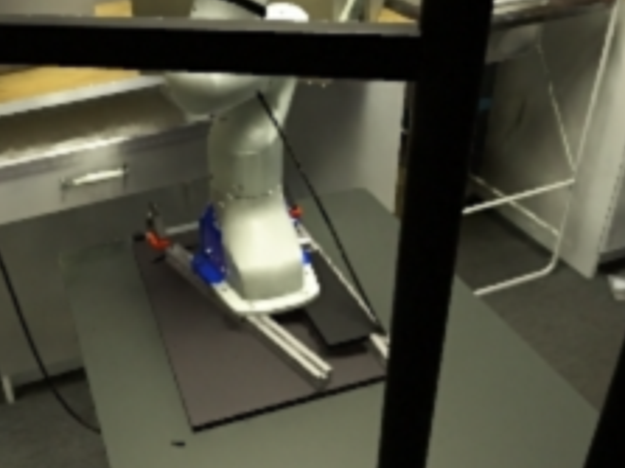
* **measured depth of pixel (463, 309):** 46 inches
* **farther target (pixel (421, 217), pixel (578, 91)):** pixel (578, 91)
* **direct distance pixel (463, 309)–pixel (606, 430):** 21 inches
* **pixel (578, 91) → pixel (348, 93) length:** 33 inches
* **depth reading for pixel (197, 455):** 36 inches
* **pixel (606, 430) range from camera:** 25 inches
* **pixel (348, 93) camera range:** 78 inches
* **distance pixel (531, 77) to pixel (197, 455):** 81 inches
